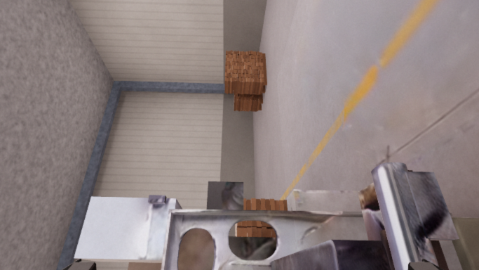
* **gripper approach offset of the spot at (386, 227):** 17.3 centimetres
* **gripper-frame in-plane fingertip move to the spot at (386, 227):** 15.4 centimetres right, 8.5 centimetres down
